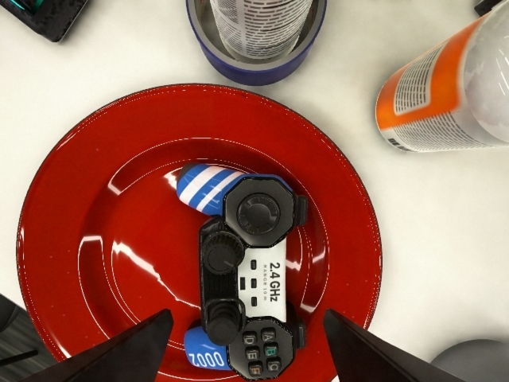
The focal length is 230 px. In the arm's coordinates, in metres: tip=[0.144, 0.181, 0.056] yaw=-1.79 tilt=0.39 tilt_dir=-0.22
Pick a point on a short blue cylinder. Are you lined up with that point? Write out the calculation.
Short blue cylinder: pixel (316, 12)
Where the gripper would land: (249, 278)
Gap right in the picture ≈ 0.041 m
Gap up in the picture ≈ 0.166 m
Picture right, in the arm's axes = (cos(yaw), sin(yaw)) = (cos(-1.79), sin(-1.79)) = (-0.217, -0.976)
Picture up, in the arm's axes = (-sin(yaw), cos(yaw)) = (0.976, -0.217)
Move = gap right × picture right + gap up × picture up = 0.041 × (-0.217, -0.976) + 0.166 × (0.976, -0.217) = (0.153, -0.076) m
Goal = tip + move = (0.144, 0.181) + (0.153, -0.076) = (0.297, 0.105) m
Length of the move = √(0.153² + (-0.076)²) = 0.171 m
Lined up (within 0.02 m)? 0.171 ≥ 0.02, so no
